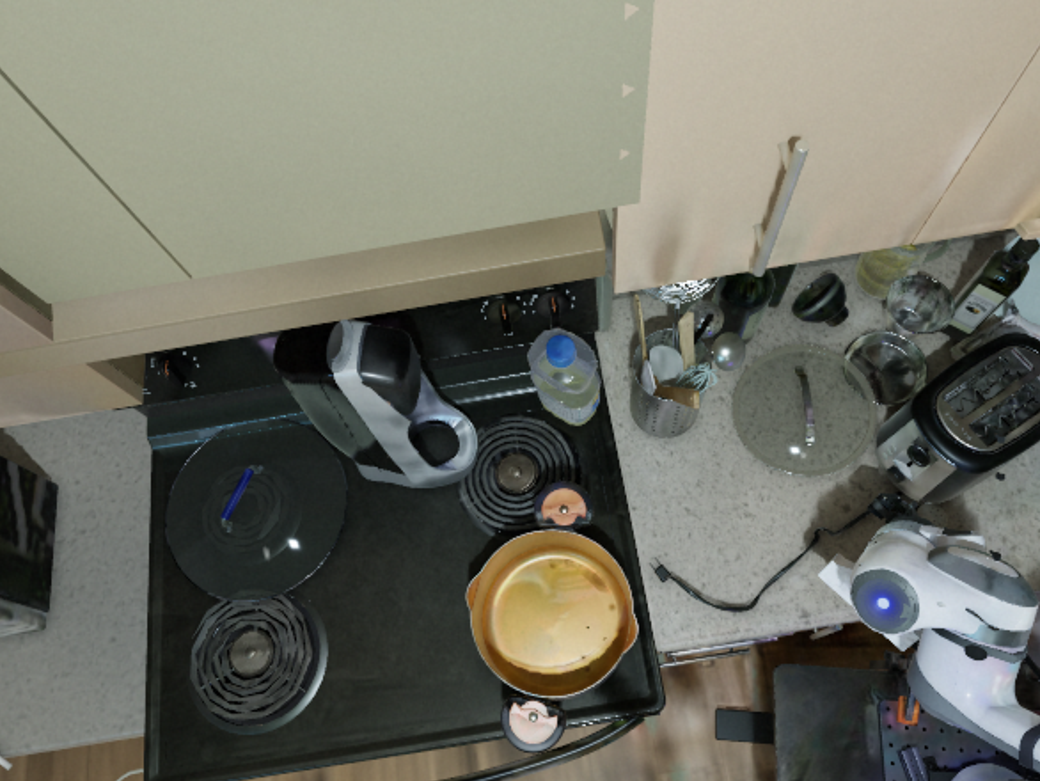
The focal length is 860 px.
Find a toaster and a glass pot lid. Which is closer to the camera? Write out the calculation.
Toaster: at (952, 425), depth ≈ 121.9 cm
Glass pot lid: at (810, 426), depth ≈ 136.5 cm
Comparison: 121.9 < 136.5
Closer to the camera: toaster
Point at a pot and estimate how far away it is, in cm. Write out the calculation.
Position in the image: (574, 622)
Endpoints: (482, 566), (614, 668)
Size in the image = sqrt((614 - 482)^2 + (668 - 566)^2) = 167 px
Real size ≈ 25.0 cm
Depth = focal length * real size / size in the image = 860 * 25.0 / 167 = 128.7 cm
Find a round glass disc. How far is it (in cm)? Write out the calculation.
Position in the image: (231, 529)
Endpoints: (165, 510), (347, 510)
Size in the image = 347 - 165 = 182 px
Real size ≈ 30.2 cm
Depth = focal length * real size / size in the image = 860 * 30.2 / 182 = 142.7 cm
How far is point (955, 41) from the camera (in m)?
0.614
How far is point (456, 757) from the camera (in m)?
2.033
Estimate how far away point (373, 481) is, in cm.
140.8
